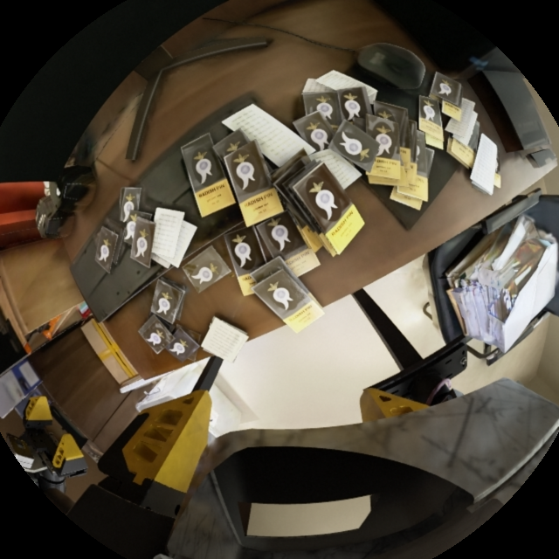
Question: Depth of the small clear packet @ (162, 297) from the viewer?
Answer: about 28.3 centimetres

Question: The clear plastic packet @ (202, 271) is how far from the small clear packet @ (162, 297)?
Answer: about 7.7 centimetres

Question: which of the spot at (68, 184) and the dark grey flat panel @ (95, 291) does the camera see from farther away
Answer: the dark grey flat panel @ (95, 291)

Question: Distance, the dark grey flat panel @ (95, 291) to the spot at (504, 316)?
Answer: about 86.6 centimetres

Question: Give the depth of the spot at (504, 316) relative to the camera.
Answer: about 32.6 centimetres

